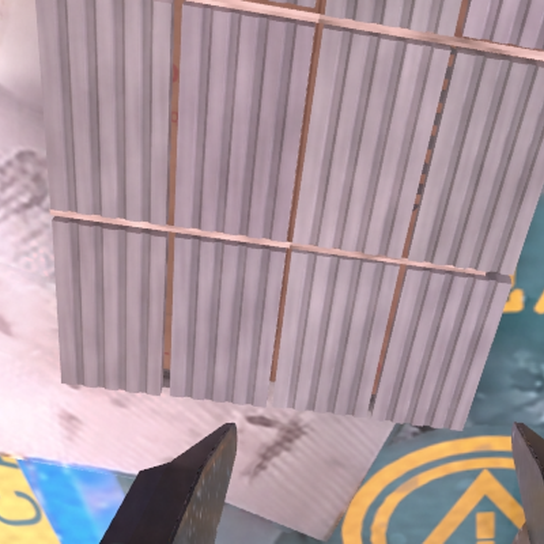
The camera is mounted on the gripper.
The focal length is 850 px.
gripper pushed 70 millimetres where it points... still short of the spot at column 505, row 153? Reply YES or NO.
YES
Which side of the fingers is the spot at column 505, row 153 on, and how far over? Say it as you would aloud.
forty-nine millimetres to the right
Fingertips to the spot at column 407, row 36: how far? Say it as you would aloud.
one hundred sixty-three millimetres
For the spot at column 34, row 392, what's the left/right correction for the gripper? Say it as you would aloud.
one hundred seventy-four millimetres to the left
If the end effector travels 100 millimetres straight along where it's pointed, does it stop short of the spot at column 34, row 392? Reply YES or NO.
YES
